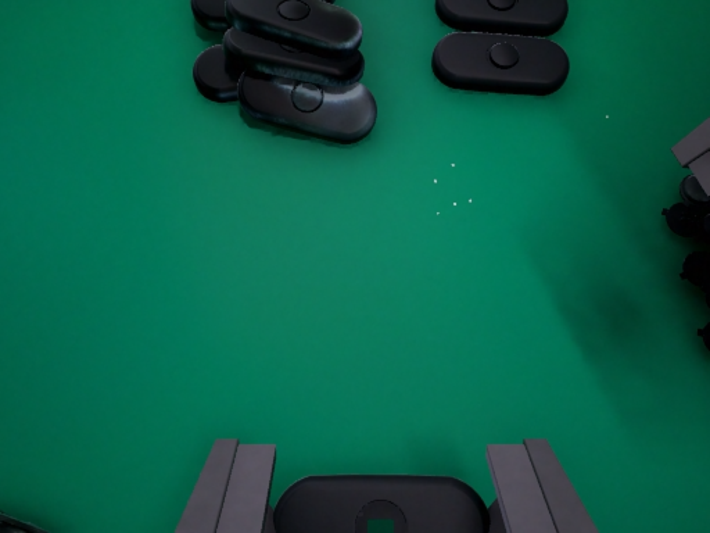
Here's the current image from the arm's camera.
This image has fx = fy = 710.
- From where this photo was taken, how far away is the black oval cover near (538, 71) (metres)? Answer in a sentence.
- The photo places the black oval cover near (538, 71) at a depth of 0.232 meters.
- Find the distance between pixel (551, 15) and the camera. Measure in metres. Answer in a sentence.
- The estimated depth of pixel (551, 15) from the camera is 0.240 meters.
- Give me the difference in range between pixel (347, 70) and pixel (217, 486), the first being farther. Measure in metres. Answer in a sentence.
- The front-to-back separation from pixel (217, 486) back to pixel (347, 70) is 0.090 meters.
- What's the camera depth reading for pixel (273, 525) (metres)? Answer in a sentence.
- In this image, the depth of pixel (273, 525) is roughly 0.145 meters.
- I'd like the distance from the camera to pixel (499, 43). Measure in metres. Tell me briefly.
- Judging by eye, pixel (499, 43) is 0.234 meters from the camera.
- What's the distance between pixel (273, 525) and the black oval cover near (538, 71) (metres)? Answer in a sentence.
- Taking depth into account, pixel (273, 525) and the black oval cover near (538, 71) are 0.164 meters apart.
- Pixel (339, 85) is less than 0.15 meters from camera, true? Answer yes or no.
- No.
